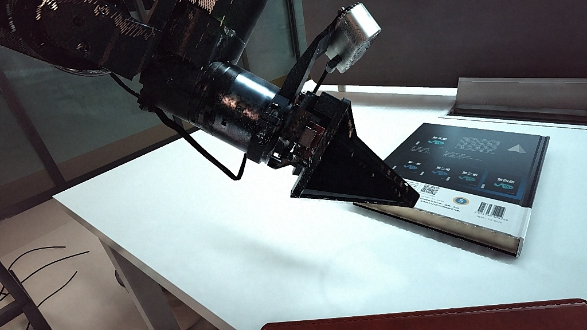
Question: How far is the cable hatch lid at (x=524, y=90) from where the picture was taken? No need to be exact.
Answer: 60 centimeters.

Question: How far is the spot at (x=488, y=278) from where the picture was taken? No need to be exact.
Answer: 27 centimeters.

Question: How far is the spot at (x=548, y=127) from where the picture was taken? No need to be exact.
Answer: 51 centimeters.

Question: How far is the spot at (x=450, y=10) from where the picture was taken? No need to be exact.
Answer: 64 centimeters.

Question: How far is the spot at (x=523, y=176) from where the picture was taken? No need to be exact.
Answer: 35 centimeters.

Question: How far is the spot at (x=523, y=143) from where the picture was taken? No need to be exact.
Answer: 42 centimeters.

Question: Find the depth of the spot at (x=280, y=274). No need to be exact.
Answer: 30 centimeters.

